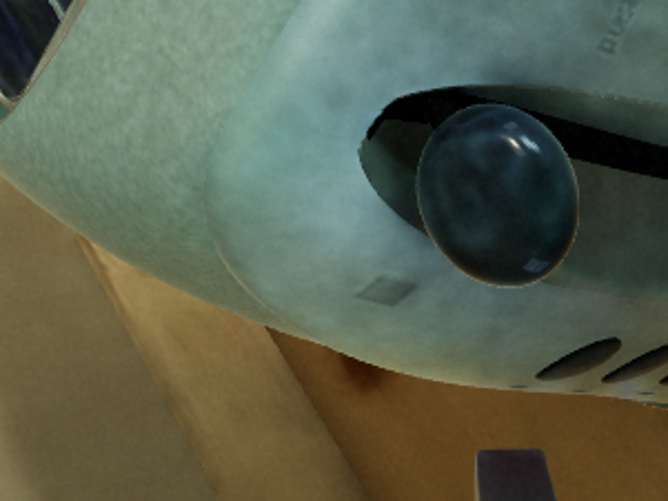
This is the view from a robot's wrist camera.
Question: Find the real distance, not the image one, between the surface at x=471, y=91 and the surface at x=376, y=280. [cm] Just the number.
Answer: 2.9

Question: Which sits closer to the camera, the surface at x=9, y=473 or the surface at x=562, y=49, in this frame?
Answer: surface at x=562, y=49

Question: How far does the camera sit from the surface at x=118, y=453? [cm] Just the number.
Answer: 40.8

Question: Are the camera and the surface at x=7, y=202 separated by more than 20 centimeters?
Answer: yes

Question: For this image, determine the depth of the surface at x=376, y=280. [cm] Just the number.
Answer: 21.9

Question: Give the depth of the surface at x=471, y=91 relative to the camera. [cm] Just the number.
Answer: 21.3

